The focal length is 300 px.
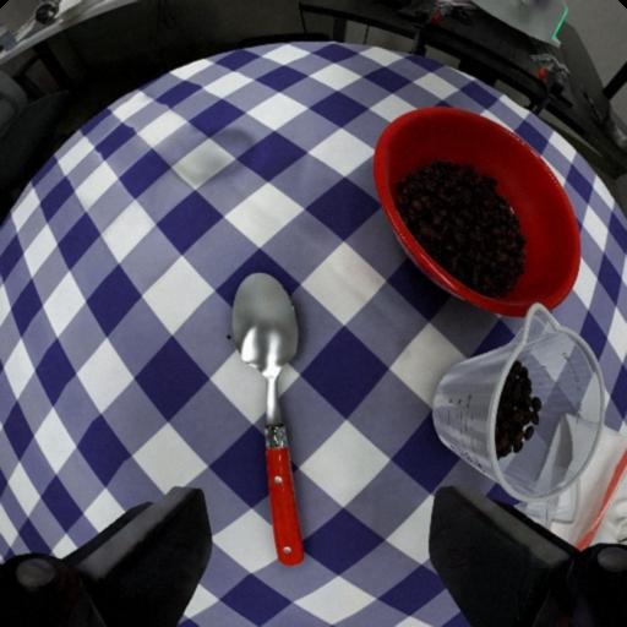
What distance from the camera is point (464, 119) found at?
0.176 metres

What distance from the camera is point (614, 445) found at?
0.455ft

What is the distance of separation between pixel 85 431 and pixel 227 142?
0.865ft

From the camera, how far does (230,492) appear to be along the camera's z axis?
0.167 metres

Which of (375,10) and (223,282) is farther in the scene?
(375,10)

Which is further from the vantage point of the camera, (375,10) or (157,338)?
(375,10)

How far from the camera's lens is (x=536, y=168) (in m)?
0.171

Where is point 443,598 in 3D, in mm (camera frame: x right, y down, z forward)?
(103, 225, 146)

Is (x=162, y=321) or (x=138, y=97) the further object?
(x=138, y=97)

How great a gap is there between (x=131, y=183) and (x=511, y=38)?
2.087ft

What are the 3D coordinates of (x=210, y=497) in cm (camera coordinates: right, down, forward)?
(-6.8, 12.2, 16.6)

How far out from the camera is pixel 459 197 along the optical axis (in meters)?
0.191

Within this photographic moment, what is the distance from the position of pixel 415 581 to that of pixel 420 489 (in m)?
0.082

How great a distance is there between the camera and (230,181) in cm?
21.6

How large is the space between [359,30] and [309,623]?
72.91 inches

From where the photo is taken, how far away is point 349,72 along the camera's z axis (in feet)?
0.828

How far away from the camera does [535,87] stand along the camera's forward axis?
0.262 metres
